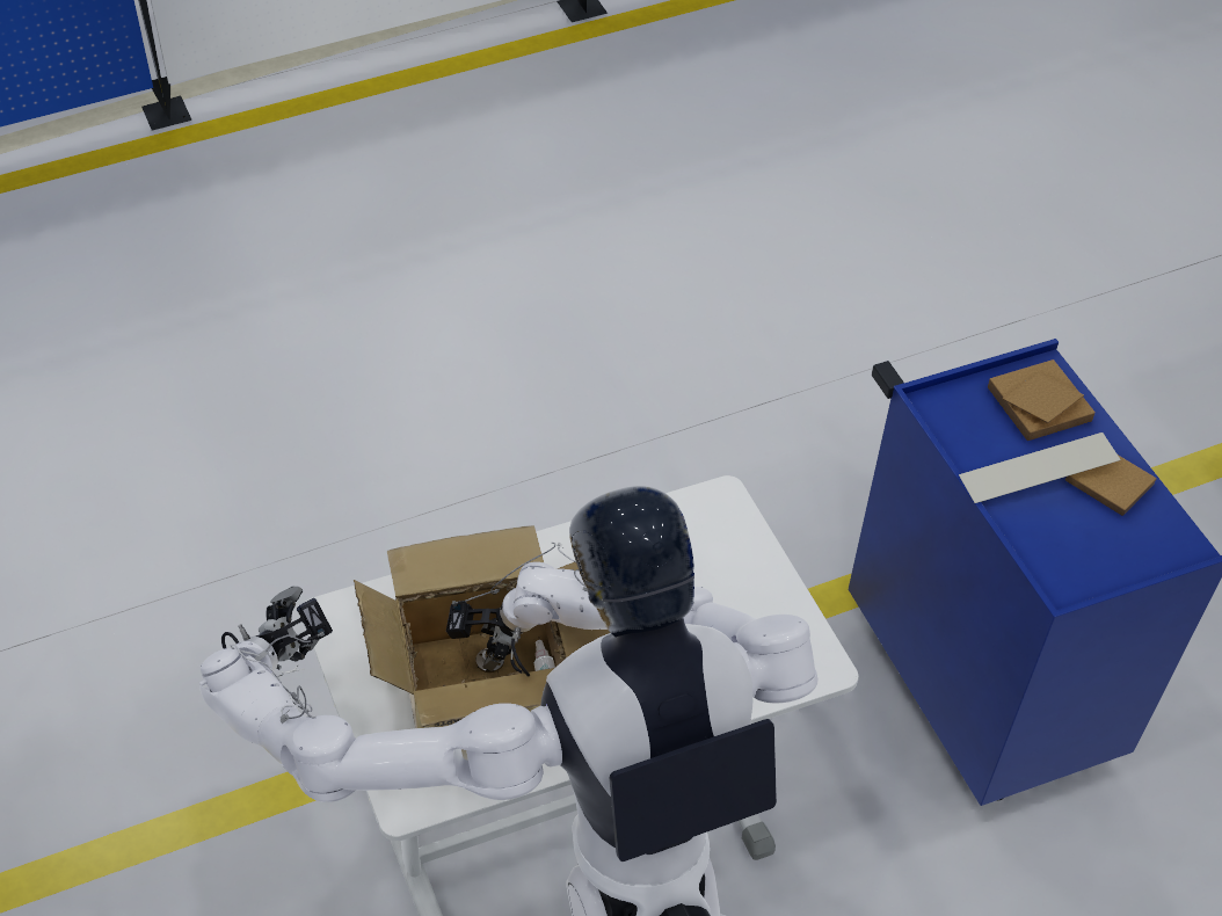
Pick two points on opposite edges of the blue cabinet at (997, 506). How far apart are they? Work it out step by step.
Physical size ~ 97.5 cm
Opposite edges: (919, 378), (1140, 738)
Size in pixels = sqrt((1140 - 919)**2 + (738 - 378)**2) = 422 px
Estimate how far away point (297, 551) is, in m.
4.56
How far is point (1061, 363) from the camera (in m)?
3.81
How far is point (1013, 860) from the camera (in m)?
3.95
